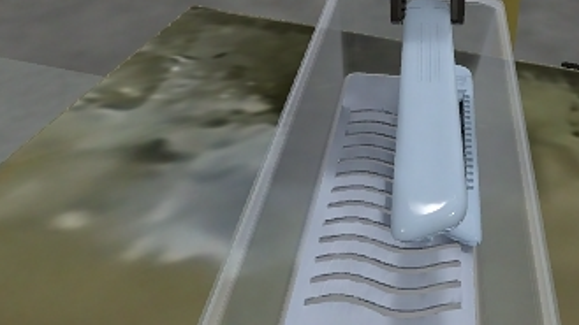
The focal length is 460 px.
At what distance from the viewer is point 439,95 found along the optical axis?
0.550 feet

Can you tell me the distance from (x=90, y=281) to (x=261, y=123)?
0.13 m

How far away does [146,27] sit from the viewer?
1982mm

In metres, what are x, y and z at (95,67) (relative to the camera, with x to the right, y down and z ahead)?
(-0.593, -0.325, 1.819)

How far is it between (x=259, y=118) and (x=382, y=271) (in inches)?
5.89

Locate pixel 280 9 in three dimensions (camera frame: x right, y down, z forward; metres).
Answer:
(0.001, -0.638, 1.990)

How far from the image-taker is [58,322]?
25.2cm

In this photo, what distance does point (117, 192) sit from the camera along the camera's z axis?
304mm

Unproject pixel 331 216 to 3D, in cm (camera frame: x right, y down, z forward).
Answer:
(2.7, 3.0, 25.6)

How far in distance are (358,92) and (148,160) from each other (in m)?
0.14

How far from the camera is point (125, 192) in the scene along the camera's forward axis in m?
0.30

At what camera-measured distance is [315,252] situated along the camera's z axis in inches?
9.54

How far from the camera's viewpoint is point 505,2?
1860 millimetres

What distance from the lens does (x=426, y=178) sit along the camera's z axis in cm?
13.9

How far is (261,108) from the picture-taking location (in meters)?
0.34
